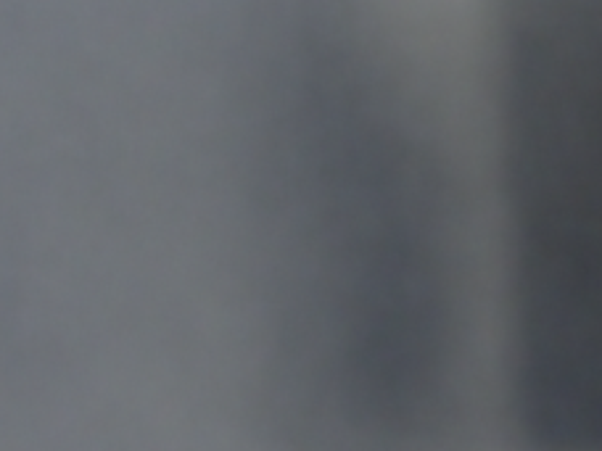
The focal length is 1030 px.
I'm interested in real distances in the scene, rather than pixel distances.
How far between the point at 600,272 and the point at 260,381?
0.103m

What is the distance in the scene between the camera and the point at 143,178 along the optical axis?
29.0 cm

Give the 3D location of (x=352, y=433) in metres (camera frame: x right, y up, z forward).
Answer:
(0.016, -0.063, 0.308)

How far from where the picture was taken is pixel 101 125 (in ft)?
0.940

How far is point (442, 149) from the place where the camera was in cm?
28.0

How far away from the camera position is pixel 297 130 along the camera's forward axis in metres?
0.282

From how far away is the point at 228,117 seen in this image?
0.927 feet

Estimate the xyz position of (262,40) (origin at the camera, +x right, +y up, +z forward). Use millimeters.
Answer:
(-10, 49, 275)

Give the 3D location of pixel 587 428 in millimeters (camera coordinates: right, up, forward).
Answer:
(84, -60, 301)

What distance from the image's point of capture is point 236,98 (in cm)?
28.1

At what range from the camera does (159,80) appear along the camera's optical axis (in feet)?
0.922

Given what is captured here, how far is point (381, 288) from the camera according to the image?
29.3 centimetres

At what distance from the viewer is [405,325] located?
0.972 ft
